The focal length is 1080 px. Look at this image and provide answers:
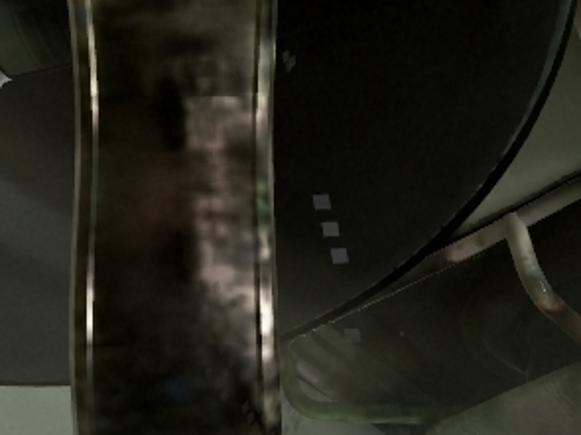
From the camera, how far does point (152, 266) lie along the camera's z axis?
81 millimetres

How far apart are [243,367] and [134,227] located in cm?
1.3

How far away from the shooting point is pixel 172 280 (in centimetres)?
8.1

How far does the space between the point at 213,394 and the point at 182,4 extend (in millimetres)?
30

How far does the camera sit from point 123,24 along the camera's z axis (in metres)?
0.085

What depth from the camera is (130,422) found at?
8.1 cm

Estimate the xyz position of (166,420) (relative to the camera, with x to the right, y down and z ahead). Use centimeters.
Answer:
(-0.9, 1.5, 8.1)

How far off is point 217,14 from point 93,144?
0.56 inches

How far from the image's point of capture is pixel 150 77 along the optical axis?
86 mm

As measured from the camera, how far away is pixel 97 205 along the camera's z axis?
0.272 feet

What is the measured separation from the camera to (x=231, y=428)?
82 mm

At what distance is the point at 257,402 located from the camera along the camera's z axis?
0.082 m

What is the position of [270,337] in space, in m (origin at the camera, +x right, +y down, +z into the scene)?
(-0.002, 0.009, 0.081)

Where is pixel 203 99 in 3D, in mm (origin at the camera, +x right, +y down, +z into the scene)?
(-7, -9, 86)

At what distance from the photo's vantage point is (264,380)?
0.081 metres
